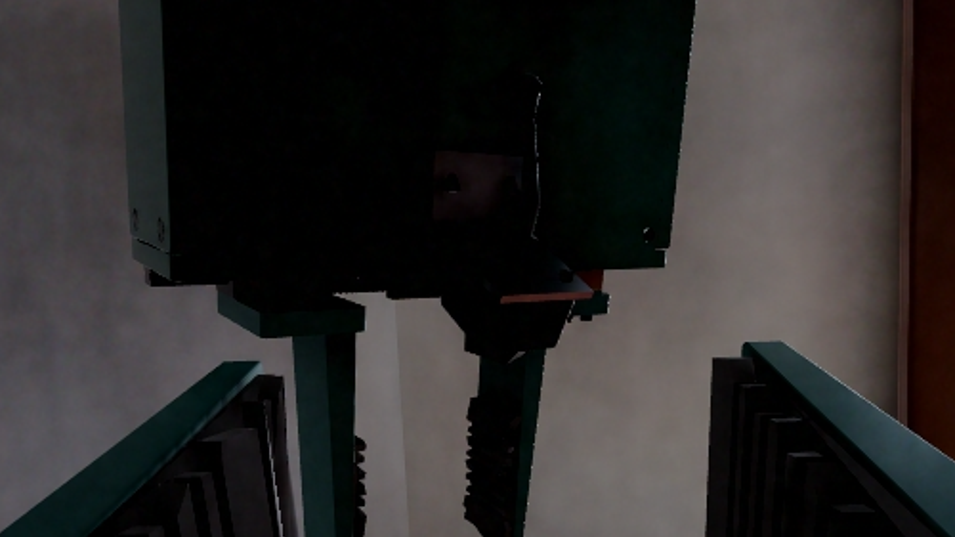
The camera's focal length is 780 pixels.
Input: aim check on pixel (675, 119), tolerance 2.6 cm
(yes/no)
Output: no
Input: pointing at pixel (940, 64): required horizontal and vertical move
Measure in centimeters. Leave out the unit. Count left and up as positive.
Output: [-19.8, 5.6]
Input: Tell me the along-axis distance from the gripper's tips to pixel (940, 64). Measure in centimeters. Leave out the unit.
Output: 31.2
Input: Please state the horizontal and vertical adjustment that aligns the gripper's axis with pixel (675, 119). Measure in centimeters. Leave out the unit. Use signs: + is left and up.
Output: [-5.1, 3.3]
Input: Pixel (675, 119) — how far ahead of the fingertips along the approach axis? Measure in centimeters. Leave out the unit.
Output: 17.1
